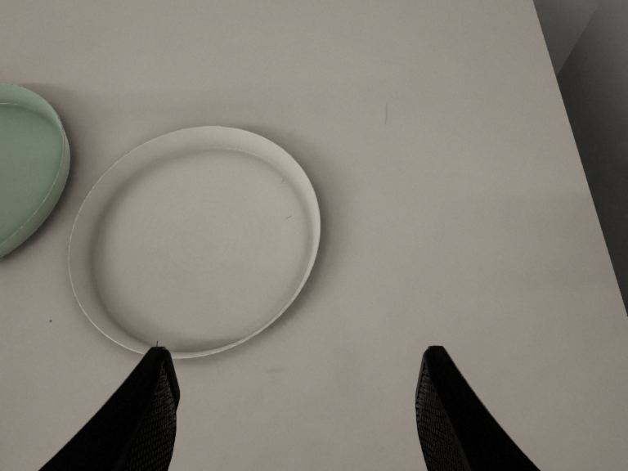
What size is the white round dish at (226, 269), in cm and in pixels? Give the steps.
Actual span: about 18.7 cm
Edge pixels: (77, 300), (311, 183)
Span in pixels = sqrt((311 - 77)^2 + (300 - 183)^2) = 262 px
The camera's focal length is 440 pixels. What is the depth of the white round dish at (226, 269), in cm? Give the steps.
Distance = focal length * actual span / span in pixels = 440 * 18.7 / 262 = 31.4 cm
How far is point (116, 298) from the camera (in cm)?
32.5
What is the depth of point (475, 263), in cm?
32.1
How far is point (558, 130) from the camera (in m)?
0.36
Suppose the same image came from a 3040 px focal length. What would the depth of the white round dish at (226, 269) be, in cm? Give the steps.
Distance = focal length * actual span / span in pixels = 3040 * 18.7 / 262 = 217.0 cm
